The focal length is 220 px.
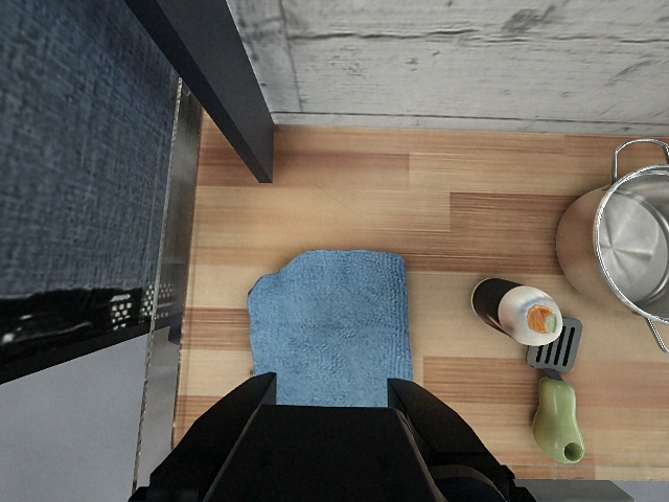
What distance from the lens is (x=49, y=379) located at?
63.8cm

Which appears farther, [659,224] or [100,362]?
[100,362]

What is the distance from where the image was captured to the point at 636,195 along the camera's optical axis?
15.6 centimetres

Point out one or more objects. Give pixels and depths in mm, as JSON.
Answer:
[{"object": "silver metal pot", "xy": [603, 248], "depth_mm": 156}]

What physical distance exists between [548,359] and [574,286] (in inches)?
2.11

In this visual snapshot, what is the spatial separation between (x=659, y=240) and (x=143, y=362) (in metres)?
0.996

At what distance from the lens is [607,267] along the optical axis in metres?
0.155

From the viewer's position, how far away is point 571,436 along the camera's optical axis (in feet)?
0.422

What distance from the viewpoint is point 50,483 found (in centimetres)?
61.5

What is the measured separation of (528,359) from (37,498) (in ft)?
4.088

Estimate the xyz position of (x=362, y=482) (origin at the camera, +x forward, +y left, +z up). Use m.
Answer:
(0.025, -0.003, -0.027)

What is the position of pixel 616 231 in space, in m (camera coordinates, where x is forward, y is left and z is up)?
(0.157, -0.204, 0.014)

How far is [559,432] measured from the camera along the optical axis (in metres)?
0.130

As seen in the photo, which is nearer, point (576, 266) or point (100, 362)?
point (576, 266)

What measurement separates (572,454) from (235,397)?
199mm

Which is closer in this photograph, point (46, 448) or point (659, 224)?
point (659, 224)

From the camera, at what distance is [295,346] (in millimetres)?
146

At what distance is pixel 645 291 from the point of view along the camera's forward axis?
0.152 meters
